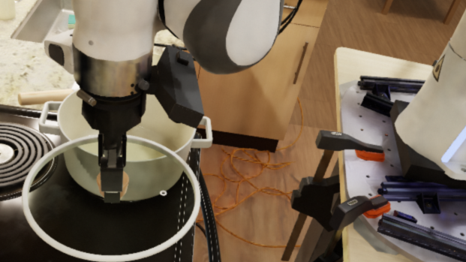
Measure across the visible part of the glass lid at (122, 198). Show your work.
True size ~ 24.4 cm
Edge pixels: (21, 198), (200, 198)
Size in the image = 200 - 21 = 179 px
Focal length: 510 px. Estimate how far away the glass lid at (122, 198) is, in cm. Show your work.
Distance from the camera = focal length * true size / size in the image = 510 * 24.4 / 179 = 69.5 cm
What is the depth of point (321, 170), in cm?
79.1
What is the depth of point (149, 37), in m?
0.545
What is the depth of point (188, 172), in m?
0.760
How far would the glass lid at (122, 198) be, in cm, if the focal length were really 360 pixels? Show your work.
Distance from the camera = focal length * true size / size in the image = 360 * 24.4 / 179 = 49.1 cm
